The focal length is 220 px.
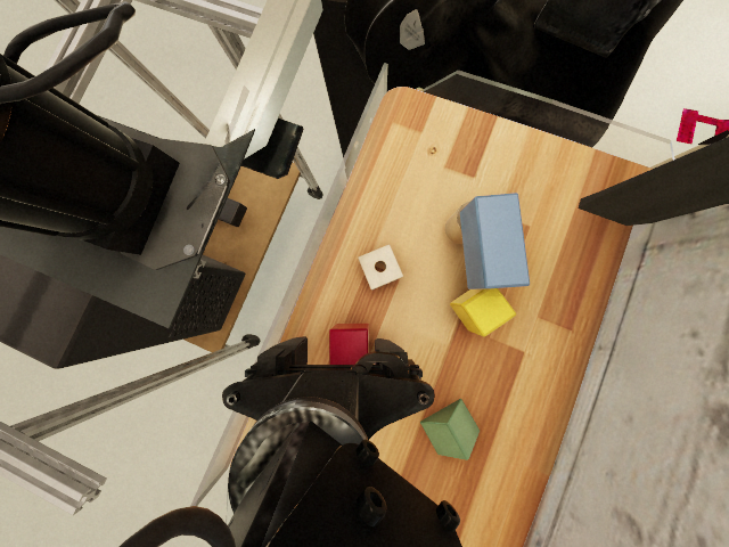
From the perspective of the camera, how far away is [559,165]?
201 millimetres

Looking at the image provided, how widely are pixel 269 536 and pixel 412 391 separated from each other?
0.280 feet

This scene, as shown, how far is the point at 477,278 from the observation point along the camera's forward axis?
14.8 centimetres

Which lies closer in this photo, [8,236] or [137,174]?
[137,174]

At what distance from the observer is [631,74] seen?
0.942 ft

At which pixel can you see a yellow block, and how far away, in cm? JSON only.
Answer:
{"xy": [480, 312], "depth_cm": 16.4}

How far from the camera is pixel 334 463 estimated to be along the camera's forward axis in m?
0.045

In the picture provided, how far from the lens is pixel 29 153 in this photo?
11.6 centimetres

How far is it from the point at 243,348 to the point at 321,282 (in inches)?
22.92

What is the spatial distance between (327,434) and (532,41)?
41.0cm

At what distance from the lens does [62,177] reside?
129 millimetres

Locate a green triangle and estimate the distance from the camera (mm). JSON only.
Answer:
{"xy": [453, 432], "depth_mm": 167}

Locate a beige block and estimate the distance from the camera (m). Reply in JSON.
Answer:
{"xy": [388, 275], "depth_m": 0.186}

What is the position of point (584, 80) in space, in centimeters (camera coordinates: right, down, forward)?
(28.5, -24.9, 29.0)

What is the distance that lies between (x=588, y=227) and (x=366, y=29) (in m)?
0.345

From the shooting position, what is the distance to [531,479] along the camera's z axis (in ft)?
0.590

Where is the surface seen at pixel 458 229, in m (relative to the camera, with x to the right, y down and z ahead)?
(0.073, -0.034, 0.174)

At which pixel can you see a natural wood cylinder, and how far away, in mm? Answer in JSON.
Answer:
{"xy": [456, 234], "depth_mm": 182}

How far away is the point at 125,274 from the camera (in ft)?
0.635

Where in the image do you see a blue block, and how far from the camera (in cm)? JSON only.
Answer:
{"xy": [485, 263], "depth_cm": 13.9}
